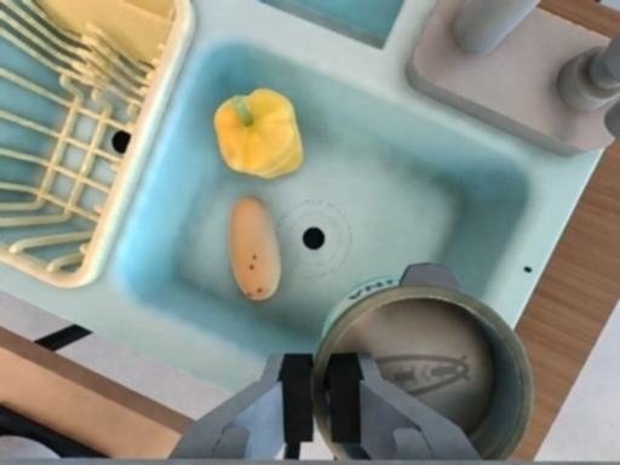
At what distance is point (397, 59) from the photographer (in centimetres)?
13.6

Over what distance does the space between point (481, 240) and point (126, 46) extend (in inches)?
10.69

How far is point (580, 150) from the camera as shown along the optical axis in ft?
0.409

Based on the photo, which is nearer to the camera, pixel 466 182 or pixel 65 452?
pixel 466 182

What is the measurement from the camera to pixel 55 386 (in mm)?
257

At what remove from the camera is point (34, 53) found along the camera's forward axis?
165 millimetres

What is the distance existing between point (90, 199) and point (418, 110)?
0.826 ft

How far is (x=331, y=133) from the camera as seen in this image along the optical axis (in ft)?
0.618

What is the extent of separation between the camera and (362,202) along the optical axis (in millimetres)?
195

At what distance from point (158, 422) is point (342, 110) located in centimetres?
34.6

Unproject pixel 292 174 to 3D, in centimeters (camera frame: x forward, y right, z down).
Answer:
(19.6, -1.4, -4.6)

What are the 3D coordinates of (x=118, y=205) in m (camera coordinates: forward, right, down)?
(0.139, -0.109, -0.015)

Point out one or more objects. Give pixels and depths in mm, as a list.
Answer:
- yellow bell pepper (260, 149): 141 mm
- yellow dish rack (103, 26): 157 mm
- brown potato (250, 265): 168 mm

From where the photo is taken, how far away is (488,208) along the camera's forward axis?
165 millimetres

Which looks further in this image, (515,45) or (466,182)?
(466,182)

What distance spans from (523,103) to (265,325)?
20.7 centimetres

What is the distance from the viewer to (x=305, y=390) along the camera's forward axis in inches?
2.66

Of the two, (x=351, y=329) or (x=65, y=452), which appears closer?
(x=351, y=329)
